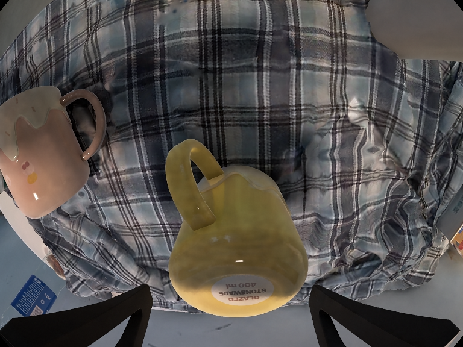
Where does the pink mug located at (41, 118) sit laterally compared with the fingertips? left 14 centimeters
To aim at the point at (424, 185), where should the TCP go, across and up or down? right 23 centimeters and up 4 centimeters
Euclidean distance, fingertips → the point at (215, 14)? 19 centimeters
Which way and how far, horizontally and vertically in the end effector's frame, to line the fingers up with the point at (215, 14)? left 1 centimeter and up 18 centimeters
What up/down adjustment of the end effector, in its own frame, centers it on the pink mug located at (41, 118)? up 11 centimeters
